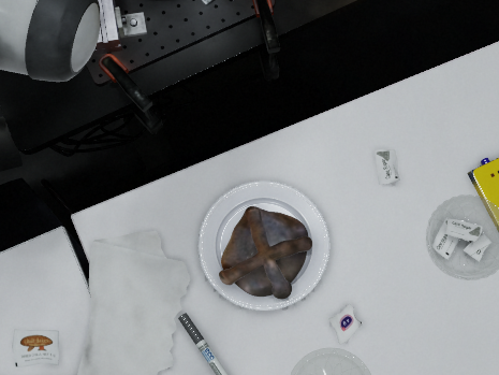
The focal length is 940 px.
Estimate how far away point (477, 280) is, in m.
1.371
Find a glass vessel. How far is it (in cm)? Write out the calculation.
Pixel: (475, 206)
Opposite edges: (464, 280), (473, 195)
Size in the image = sqrt((473 - 464)**2 + (280 - 195)**2) = 85 px
Physical size ~ 12.4 cm
Depth = focal length * physical size / size in the image = 940 * 12.4 / 85 = 137.1 cm
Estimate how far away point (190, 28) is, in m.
1.423
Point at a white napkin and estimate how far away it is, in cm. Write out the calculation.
Pixel: (143, 322)
Opposite edges: (91, 312), (174, 322)
Size in the image = sqrt((174 - 91)**2 + (322 - 312)**2) = 84 px
Physical size ~ 11.9 cm
Depth = focal length * physical size / size in the image = 940 * 11.9 / 84 = 133.2 cm
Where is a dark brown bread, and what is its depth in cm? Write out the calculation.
Pixel: (267, 235)
Opposite edges: (248, 293), (283, 213)
Size in the image = sqrt((283 - 248)**2 + (293 - 213)**2) = 87 px
Physical size ~ 12.6 cm
Depth = focal length * physical size / size in the image = 940 * 12.6 / 87 = 136.1 cm
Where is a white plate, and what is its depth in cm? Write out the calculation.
Pixel: (211, 232)
Opposite edges: (198, 245), (329, 245)
Size in the image = 329 - 198 = 131 px
Physical size ~ 18.9 cm
Depth = focal length * physical size / size in the image = 940 * 18.9 / 131 = 135.6 cm
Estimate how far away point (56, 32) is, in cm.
84.1
